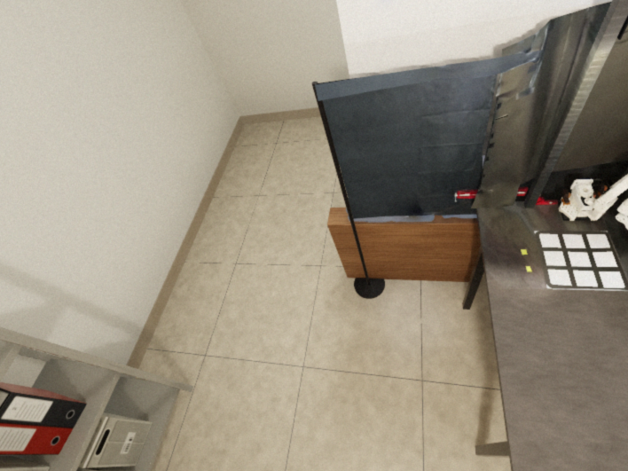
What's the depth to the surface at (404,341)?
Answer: about 1.62 m
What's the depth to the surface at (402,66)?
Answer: about 0.90 m
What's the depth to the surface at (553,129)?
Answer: about 0.89 m
